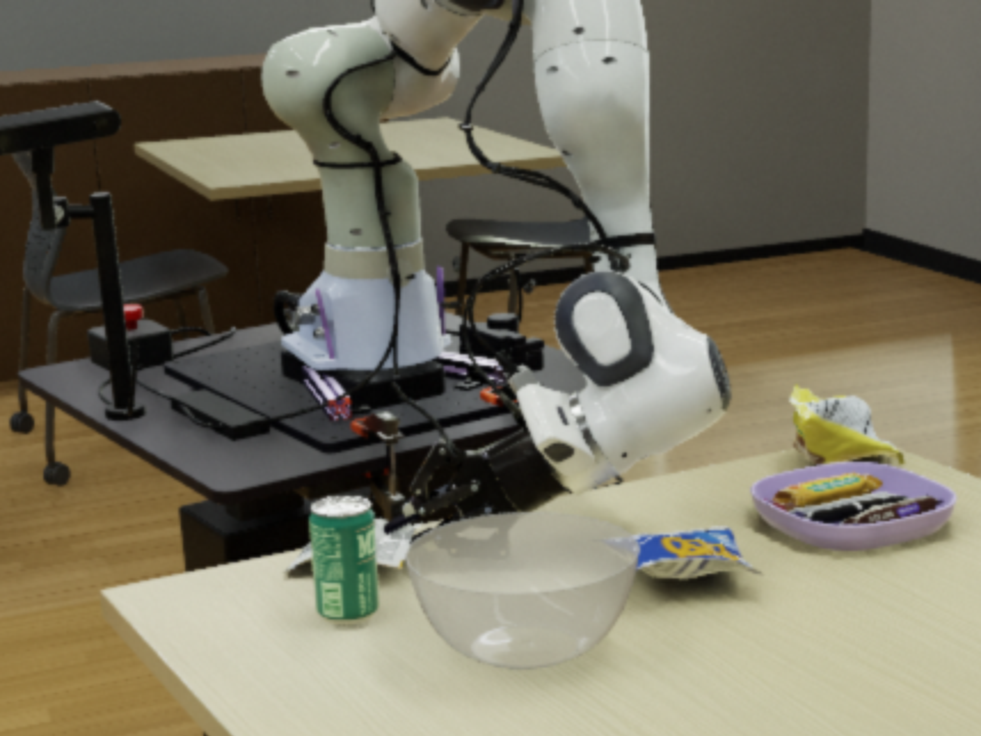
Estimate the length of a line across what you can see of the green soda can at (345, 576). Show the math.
Actual size: about 11.6 cm
Edge pixels: (340, 496), (348, 623)
Size in the image = sqrt((348 - 340)^2 + (623 - 496)^2) = 127 px
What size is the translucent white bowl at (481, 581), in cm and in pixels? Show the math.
Actual size: about 18.0 cm
Edge pixels: (413, 590), (631, 590)
Size in the image = 631 - 413 = 218 px
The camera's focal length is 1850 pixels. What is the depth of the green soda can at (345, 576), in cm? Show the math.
Distance from the camera = focal length * actual size / size in the image = 1850 * 11.6 / 127 = 169.0 cm
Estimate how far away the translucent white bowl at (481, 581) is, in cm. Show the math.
Distance from the camera = focal length * actual size / size in the image = 1850 * 18.0 / 218 = 152.8 cm
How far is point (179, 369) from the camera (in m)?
2.364
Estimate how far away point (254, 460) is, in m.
2.030
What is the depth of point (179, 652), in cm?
161.0
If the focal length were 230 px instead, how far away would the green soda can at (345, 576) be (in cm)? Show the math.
Distance from the camera = focal length * actual size / size in the image = 230 * 11.6 / 127 = 21.0 cm
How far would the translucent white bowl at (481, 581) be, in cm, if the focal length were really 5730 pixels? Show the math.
Distance from the camera = focal length * actual size / size in the image = 5730 * 18.0 / 218 = 473.1 cm
